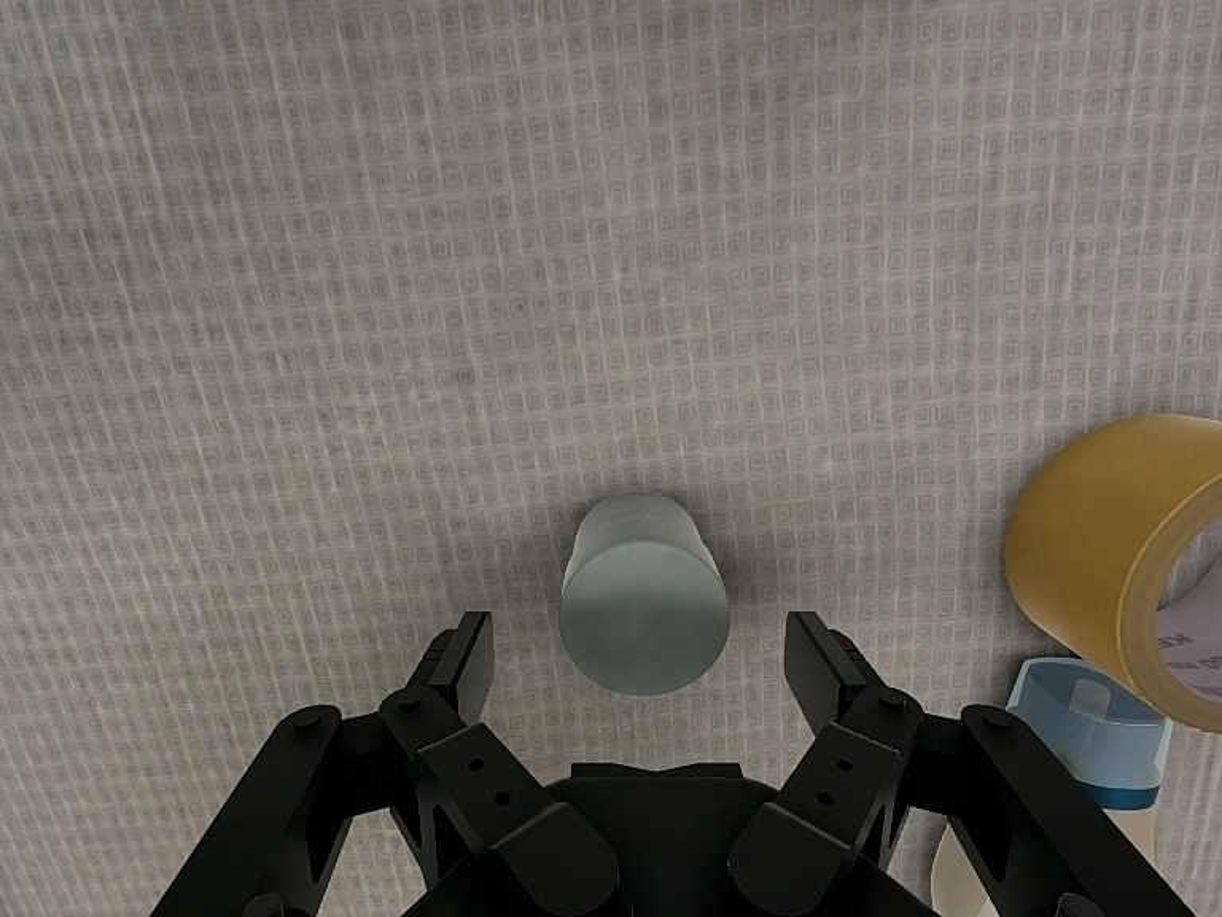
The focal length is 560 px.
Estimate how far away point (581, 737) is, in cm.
24.0
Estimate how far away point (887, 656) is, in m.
0.230
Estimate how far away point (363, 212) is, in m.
0.190
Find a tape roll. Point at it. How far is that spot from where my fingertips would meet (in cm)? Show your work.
Where the fingertips would meet: at (638, 629), depth ≈ 16.8 cm
Tape roll: at (1146, 478), depth ≈ 17.3 cm
Ahead = object depth − fingertip depth = 17.3 − 16.8 = 0.5 cm
Right of the fingertips ≈ 15.8 cm
Down from the fingertips ≈ -4.6 cm
Distance = √(ahead² + right² + down²) = √(0.5² + 15.8² + (-4.6)²) = 16.5 cm
